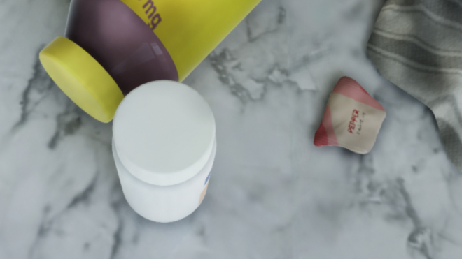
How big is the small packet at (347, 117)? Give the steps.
Real size ≈ 3.5 cm
Edge pixels: (325, 108), (379, 130)
Size in the image = √((379 - 325)² + (130 - 108)²) = 58 px
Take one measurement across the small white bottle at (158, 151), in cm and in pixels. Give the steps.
Real size ≈ 4.9 cm
Edge pixels: (112, 151), (215, 151)
Size in the image = 215 - 112 = 103 px
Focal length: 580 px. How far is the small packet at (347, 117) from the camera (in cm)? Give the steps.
Depth = focal length × real size / size in the image = 580 × 3.5 / 58 = 35.0 cm
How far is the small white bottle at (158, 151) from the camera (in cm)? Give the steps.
Depth = focal length × real size / size in the image = 580 × 4.9 / 103 = 27.6 cm
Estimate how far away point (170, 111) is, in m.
0.267
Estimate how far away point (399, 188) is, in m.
0.356
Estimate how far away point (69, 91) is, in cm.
33.8
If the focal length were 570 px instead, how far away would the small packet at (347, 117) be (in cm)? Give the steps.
Depth = focal length × real size / size in the image = 570 × 3.5 / 58 = 34.4 cm
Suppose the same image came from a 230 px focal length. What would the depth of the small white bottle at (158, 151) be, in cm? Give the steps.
Depth = focal length × real size / size in the image = 230 × 4.9 / 103 = 10.9 cm
